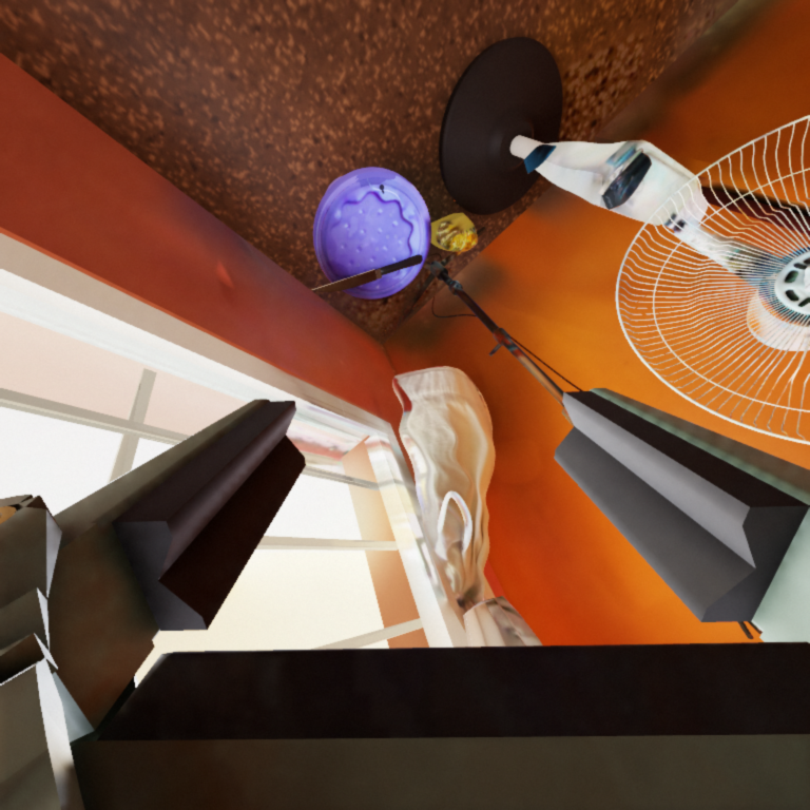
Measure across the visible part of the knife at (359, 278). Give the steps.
Physical size ≈ 21.6 cm
Endpoints: (322, 291), (422, 258)
Apparent size = √((422 - 322)² + (291 - 258)²) = 105 px
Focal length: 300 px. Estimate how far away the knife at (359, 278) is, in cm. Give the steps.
Distance from the camera = focal length × physical size / apparent size = 300 × 21.6 / 105 = 61.7 cm
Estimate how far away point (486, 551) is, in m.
0.510
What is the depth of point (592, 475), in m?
0.075
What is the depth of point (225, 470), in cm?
5.4
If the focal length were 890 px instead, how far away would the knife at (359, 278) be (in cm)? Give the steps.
Distance from the camera = focal length × physical size / apparent size = 890 × 21.6 / 105 = 183.1 cm
